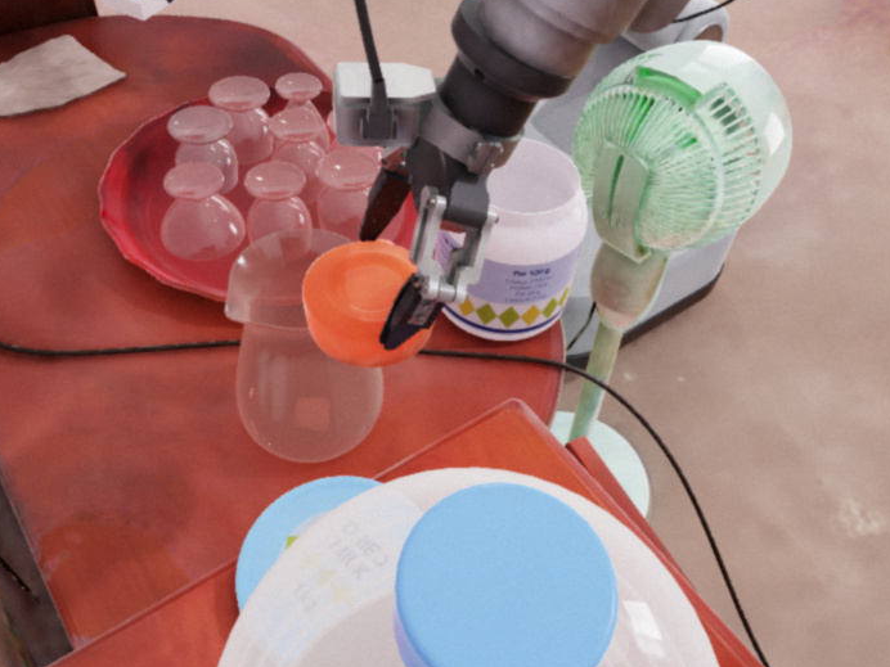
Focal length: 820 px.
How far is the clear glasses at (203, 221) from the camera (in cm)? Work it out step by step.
Physical span: about 10.1 cm
Edge pixels: (203, 161), (203, 260)
Apparent span = 260 - 161 = 99 px
Depth = focal length * physical span / apparent span = 820 * 10.1 / 99 = 83.7 cm
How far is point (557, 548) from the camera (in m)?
0.17
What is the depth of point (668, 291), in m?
1.60
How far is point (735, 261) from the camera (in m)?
1.92
